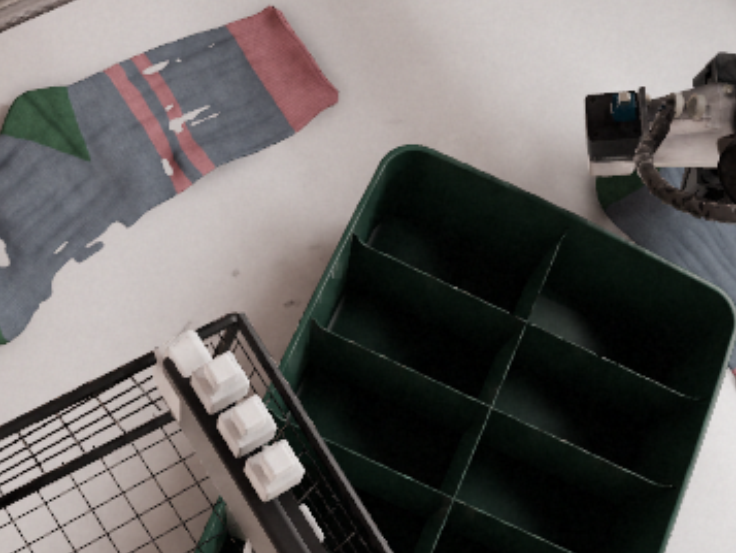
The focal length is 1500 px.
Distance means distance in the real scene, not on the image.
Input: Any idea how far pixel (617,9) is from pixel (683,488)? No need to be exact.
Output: 36cm.
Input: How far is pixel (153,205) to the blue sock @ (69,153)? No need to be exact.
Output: 6cm.
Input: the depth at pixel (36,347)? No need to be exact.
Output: 89cm.
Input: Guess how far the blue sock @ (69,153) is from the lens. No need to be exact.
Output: 93cm.
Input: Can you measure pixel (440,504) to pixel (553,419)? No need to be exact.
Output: 11cm.
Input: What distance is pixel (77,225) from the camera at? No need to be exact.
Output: 92cm.
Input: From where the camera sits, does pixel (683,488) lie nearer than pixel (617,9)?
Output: Yes.
